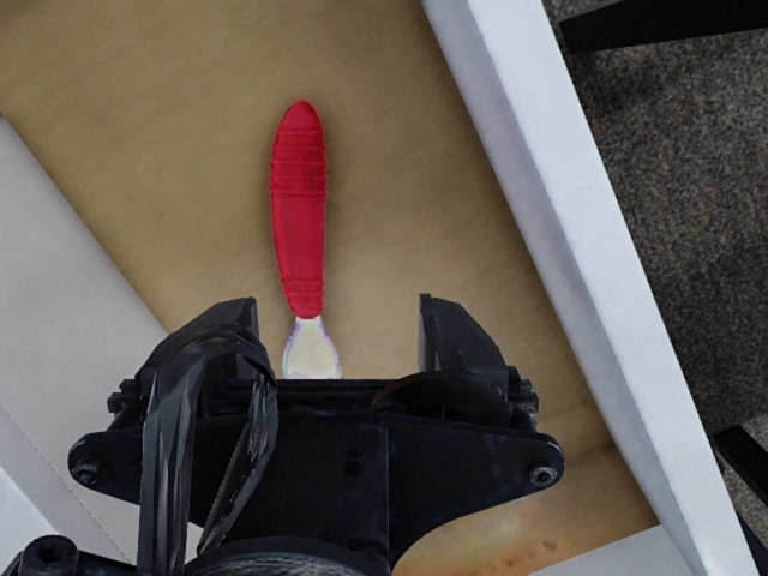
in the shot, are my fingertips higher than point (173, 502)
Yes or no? Yes.
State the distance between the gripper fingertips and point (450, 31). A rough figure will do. 0.09 m.
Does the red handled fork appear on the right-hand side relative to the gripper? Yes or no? No.
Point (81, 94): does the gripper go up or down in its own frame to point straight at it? Up.
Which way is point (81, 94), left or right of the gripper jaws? Left.
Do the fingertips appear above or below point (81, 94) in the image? Below.
